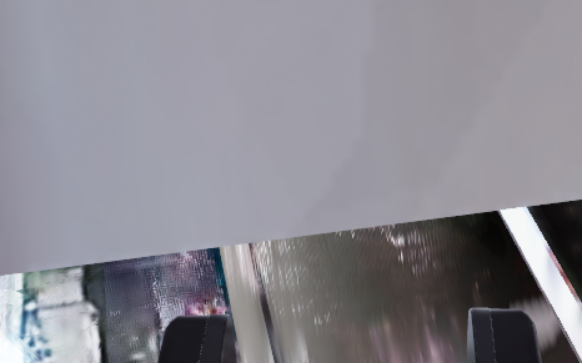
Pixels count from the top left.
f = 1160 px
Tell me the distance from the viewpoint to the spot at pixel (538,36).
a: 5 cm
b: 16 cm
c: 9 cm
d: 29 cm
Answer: c: 9 cm
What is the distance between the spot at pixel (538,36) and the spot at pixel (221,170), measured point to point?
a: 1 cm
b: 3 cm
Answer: b: 3 cm
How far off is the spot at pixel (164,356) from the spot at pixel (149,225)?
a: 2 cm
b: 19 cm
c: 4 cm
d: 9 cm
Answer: a: 2 cm
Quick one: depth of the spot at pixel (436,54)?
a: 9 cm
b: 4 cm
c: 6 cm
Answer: a: 9 cm
